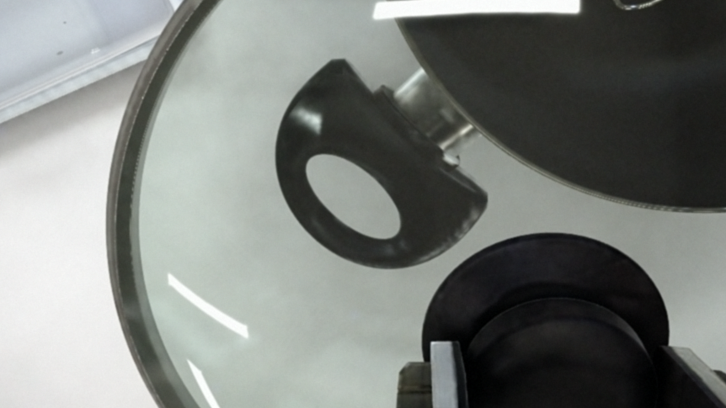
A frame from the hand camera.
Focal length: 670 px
nearer the camera? the spot at pixel (27, 106) or the spot at pixel (546, 292)
Tell me briefly.
The spot at pixel (546, 292).
nearer the camera? the spot at pixel (40, 303) or the spot at pixel (437, 373)
Tell me briefly.
The spot at pixel (437, 373).
distance camera the spot at pixel (628, 321)
Use millimeters. Tell me briefly.
164 mm from the camera.
What is the distance between the spot at pixel (437, 373) and the spot at pixel (639, 322), measured point to point in millimeters? Tell me briefly.
Approximately 58 mm.
